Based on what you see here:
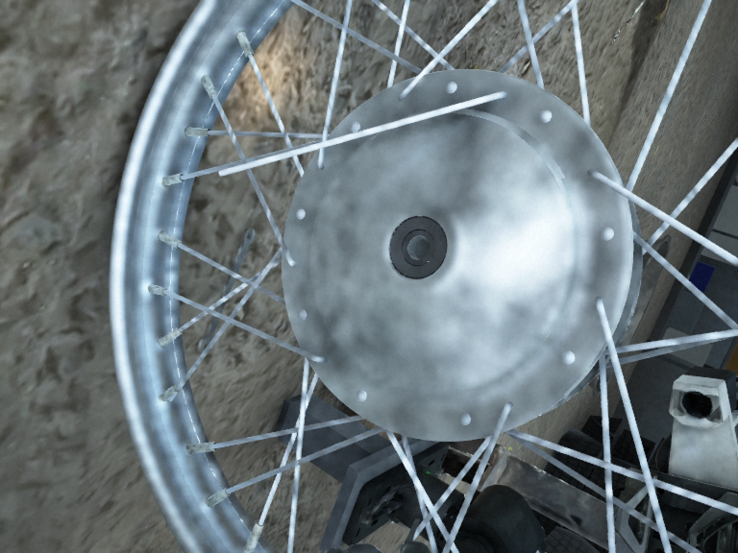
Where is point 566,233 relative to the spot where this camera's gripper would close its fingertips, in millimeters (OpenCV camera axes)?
(92, -67, 194)

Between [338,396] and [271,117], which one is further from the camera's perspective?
[271,117]

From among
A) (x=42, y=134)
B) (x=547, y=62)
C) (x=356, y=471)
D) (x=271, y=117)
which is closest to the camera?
(x=42, y=134)

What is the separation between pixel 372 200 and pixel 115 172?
215 mm

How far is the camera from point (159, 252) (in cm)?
46.1

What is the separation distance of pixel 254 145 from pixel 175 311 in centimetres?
16.2

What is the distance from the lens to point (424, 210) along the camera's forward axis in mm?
313

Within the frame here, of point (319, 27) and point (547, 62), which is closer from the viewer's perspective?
point (319, 27)

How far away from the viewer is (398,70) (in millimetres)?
676

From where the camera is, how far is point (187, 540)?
384mm

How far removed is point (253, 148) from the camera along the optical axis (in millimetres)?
540

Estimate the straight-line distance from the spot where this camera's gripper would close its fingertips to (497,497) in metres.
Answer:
0.587

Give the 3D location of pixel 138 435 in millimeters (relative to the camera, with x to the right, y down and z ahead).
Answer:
(-153, 105, 411)

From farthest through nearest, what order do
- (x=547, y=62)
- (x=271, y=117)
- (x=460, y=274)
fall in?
(x=547, y=62), (x=271, y=117), (x=460, y=274)

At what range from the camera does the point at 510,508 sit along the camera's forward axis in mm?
631

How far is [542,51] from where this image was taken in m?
0.987

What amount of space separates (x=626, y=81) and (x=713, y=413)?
3.813ft

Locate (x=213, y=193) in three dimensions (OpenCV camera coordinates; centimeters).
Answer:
(-13.1, -7.0, 52.5)

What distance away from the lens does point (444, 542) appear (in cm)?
62.7

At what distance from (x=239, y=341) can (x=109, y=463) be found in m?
0.163

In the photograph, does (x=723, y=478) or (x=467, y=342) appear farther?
(x=723, y=478)

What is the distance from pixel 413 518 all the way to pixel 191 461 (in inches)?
12.37

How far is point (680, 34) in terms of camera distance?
5.573 feet

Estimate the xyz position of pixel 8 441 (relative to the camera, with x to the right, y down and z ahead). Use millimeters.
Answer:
(-262, 120, 451)

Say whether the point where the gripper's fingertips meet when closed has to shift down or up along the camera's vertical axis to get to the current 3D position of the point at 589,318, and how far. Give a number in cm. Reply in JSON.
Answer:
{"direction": "up", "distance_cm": 2.7}

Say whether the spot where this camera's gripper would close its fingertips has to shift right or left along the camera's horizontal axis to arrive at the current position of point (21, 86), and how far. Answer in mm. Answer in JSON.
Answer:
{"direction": "left", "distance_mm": 206}

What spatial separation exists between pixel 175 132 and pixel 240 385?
0.306m
